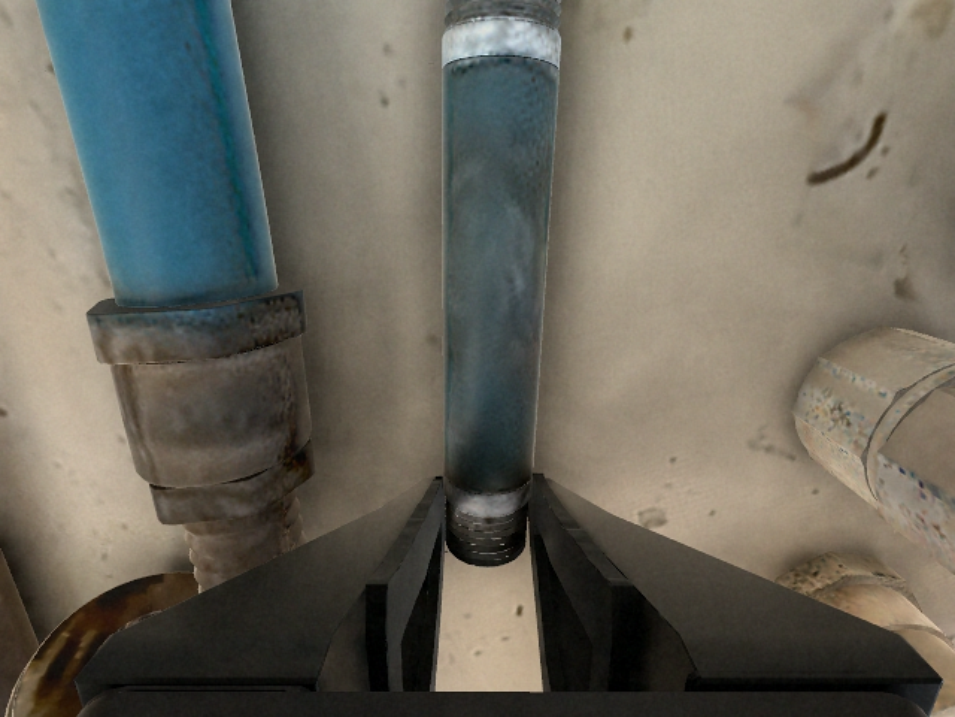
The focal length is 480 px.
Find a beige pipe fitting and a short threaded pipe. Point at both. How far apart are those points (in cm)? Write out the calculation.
Beige pipe fitting: at (845, 413), depth ≈ 10.5 cm
Short threaded pipe: at (487, 193), depth ≈ 8.4 cm
Difference across the image ≈ 8.8 cm
Depth difference = 10.5 - 8.4 = 2.1 cm
Distance = √(difference across the image² + depth difference²) = √(8.8² + 2.1²) = 9.0 cm
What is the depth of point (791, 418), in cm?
12.2
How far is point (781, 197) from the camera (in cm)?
10.5
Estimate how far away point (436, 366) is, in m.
0.116
